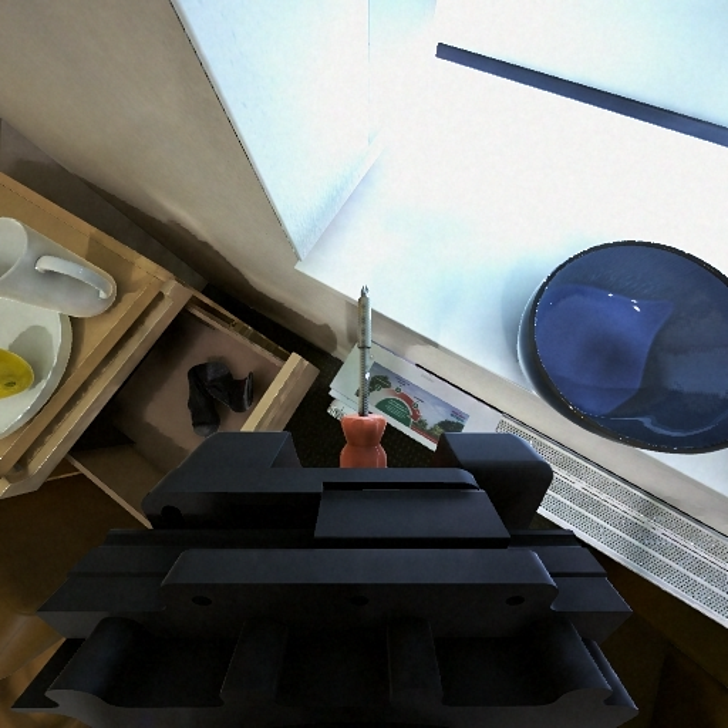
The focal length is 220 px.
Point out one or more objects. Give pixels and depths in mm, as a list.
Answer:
- white mug [31,262]: 244 mm
- dark blue bowl [595,343]: 237 mm
- screwdriver [373,427]: 129 mm
- black socks [236,393]: 452 mm

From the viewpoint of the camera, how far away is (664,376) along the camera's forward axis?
215 millimetres

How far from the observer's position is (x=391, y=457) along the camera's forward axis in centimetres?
93.8

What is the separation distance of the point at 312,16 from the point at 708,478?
0.53m

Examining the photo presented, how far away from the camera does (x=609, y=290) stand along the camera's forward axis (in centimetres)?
23.1

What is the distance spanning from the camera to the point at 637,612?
60.2 centimetres

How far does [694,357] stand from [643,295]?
72 millimetres

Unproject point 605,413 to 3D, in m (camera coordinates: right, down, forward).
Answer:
(0.240, 0.049, 0.215)

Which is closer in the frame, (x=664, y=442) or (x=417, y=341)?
(x=664, y=442)

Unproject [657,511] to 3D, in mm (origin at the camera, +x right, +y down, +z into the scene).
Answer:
(480, 241, 352)

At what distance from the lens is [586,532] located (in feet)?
1.15

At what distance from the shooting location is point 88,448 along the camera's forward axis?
392 millimetres

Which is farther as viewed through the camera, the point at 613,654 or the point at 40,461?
the point at 613,654

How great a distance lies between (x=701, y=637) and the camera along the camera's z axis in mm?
496

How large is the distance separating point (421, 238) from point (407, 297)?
0.09 m

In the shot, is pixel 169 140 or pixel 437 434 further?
pixel 437 434

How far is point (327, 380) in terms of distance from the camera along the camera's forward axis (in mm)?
1021

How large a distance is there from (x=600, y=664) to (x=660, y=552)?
59.2 cm
